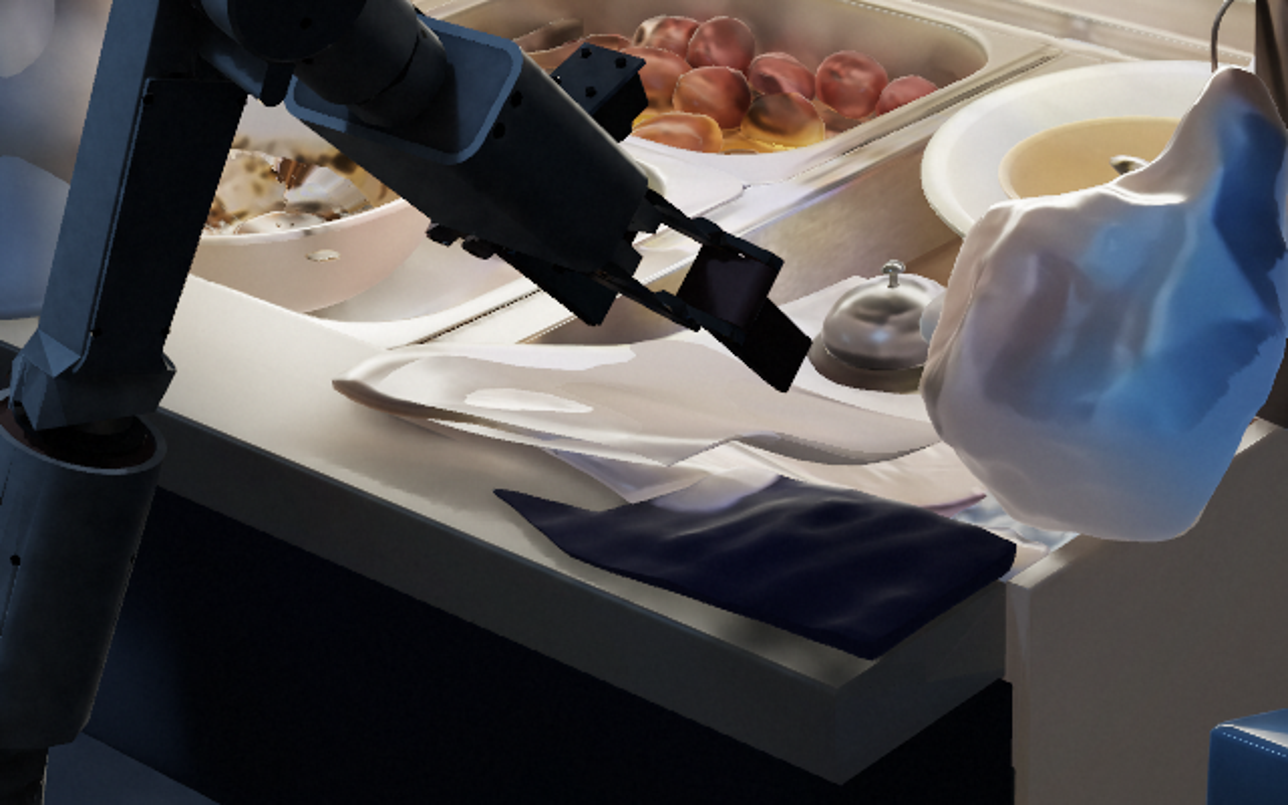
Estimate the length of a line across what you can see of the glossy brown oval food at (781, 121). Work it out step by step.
Actual size ≈ 5.0 cm
Edge pixels: (740, 121), (823, 121)
Apparent size = 823 − 740 = 83 px
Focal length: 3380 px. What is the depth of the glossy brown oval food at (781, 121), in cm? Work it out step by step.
Distance = focal length × actual size / apparent size = 3380 × 5.0 / 83 = 203.6 cm
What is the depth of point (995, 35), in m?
1.907
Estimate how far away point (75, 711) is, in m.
1.004
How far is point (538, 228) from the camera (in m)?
1.052
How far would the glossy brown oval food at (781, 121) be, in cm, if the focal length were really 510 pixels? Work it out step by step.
Distance = focal length × actual size / apparent size = 510 × 5.0 / 83 = 30.7 cm
